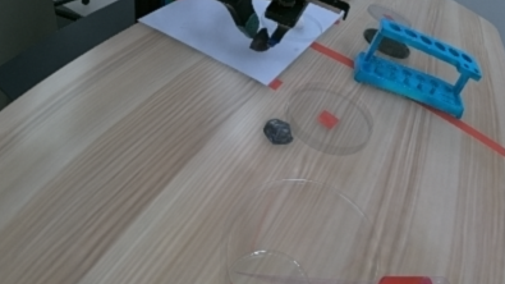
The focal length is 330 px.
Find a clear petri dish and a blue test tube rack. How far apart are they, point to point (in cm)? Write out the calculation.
Clear petri dish: at (324, 129), depth ≈ 32.9 cm
Blue test tube rack: at (432, 92), depth ≈ 39.8 cm
Offset in the image plane ≈ 16.9 cm
Depth offset = 39.8 - 32.9 = 6.9 cm
Total distance = sqrt(offset in the image plane^2 + depth offset^2) = sqrt(16.9^2 + 6.9^2) = 18.3 cm
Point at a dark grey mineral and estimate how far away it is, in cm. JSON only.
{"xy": [275, 131], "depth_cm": 29.9}
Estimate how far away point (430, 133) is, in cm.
36.9
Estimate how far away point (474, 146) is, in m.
0.374
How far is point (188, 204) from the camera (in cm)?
24.6
